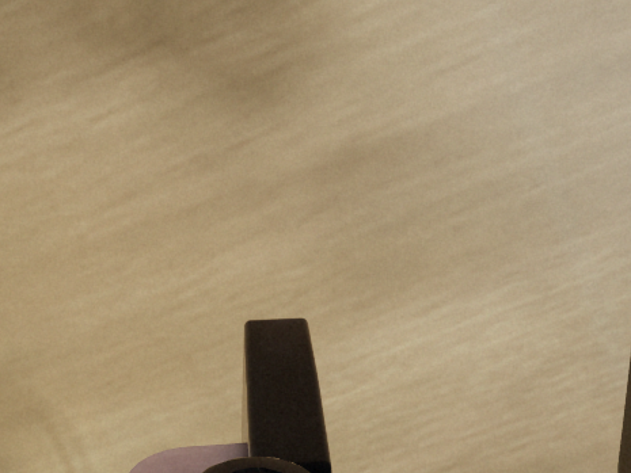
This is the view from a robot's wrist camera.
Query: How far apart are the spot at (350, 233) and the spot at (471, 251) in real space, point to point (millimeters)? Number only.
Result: 22
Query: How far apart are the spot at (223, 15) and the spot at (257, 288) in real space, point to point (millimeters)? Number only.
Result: 50
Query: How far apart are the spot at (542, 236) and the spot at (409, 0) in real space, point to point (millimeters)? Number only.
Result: 50
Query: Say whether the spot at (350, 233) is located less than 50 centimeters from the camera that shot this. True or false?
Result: true
